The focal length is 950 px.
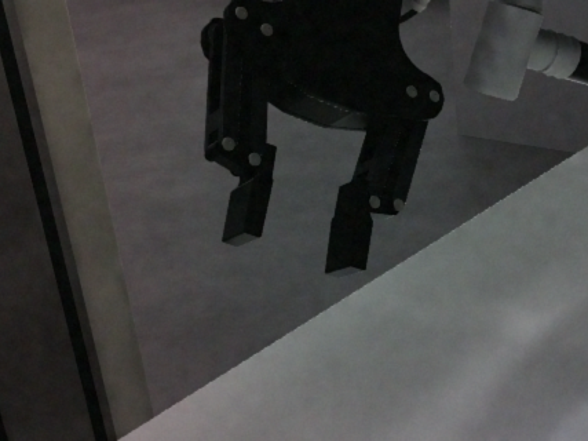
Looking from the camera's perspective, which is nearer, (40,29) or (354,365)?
(354,365)

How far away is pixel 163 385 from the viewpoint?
186.8 cm

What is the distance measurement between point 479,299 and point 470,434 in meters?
0.119

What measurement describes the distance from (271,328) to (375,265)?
0.347 meters

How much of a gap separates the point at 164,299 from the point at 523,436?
1863 mm

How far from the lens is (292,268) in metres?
2.282

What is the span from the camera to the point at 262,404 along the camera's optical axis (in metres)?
0.441

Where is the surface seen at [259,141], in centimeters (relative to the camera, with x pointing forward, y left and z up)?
(31.2, 1.1, 2.6)

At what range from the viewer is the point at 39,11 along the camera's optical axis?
60.4cm

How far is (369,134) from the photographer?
349 mm

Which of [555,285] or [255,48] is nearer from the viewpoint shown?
[255,48]

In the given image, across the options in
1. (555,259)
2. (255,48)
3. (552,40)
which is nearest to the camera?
(552,40)

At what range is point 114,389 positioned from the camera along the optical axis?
70.6 cm

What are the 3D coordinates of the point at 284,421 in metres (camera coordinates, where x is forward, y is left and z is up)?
(0.427, 0.004, -0.090)

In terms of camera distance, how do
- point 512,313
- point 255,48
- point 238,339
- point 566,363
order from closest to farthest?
point 255,48 < point 566,363 < point 512,313 < point 238,339

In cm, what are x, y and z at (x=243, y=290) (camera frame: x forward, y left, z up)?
(220.7, 11.9, -16.2)

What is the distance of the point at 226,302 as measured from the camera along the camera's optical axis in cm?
216.0

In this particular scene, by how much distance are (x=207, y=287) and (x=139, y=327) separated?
0.212 m

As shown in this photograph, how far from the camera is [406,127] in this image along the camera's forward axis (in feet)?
1.174

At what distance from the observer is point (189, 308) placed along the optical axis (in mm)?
2158

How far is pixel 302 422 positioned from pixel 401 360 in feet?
0.213

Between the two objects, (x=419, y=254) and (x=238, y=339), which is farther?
(x=238, y=339)

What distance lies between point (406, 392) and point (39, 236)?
0.983 ft
